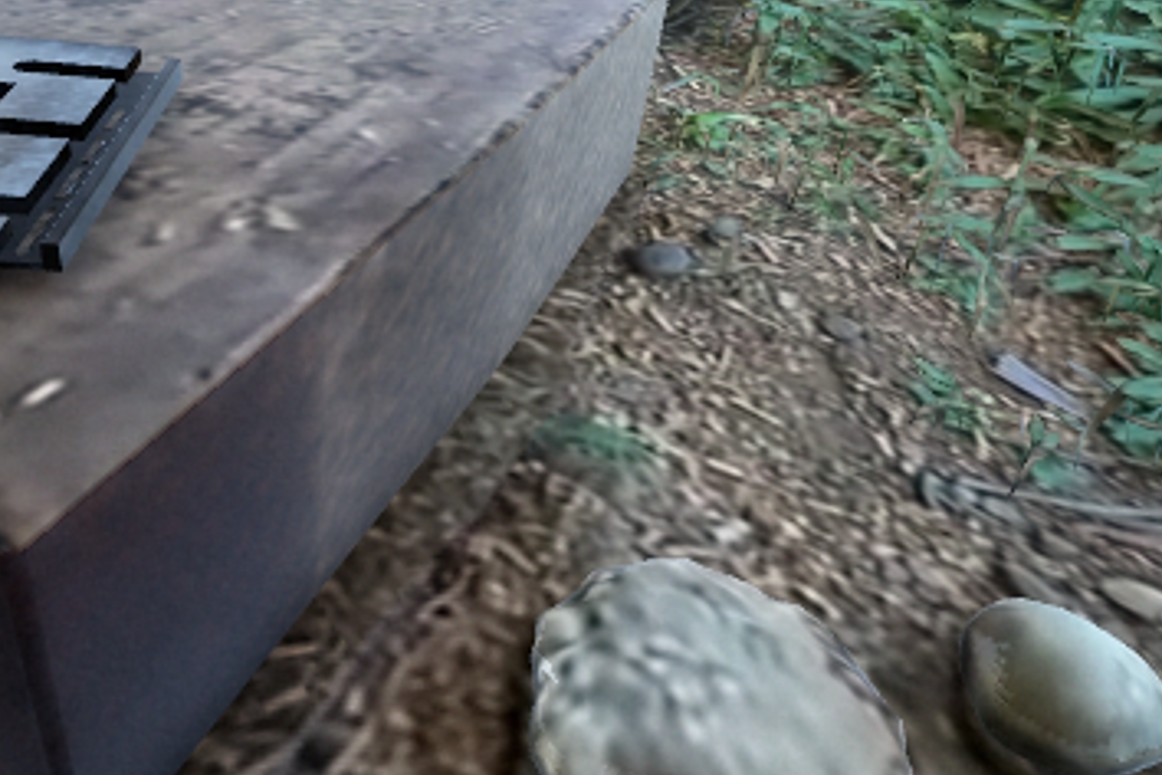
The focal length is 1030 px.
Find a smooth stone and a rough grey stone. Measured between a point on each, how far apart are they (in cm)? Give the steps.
Smooth stone: at (1075, 701), depth: about 17.0 cm
Rough grey stone: at (799, 753), depth: about 15.0 cm
Offset in the image plane: about 5.2 cm
Depth offset = 17.0 - 15.0 = 2.0 cm
Distance = sqrt(offset in the image plane^2 + depth offset^2) = sqrt(5.2^2 + 2.0^2) = 5.6 cm
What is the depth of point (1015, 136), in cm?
36.7
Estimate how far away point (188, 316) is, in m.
0.136
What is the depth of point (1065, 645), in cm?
17.4
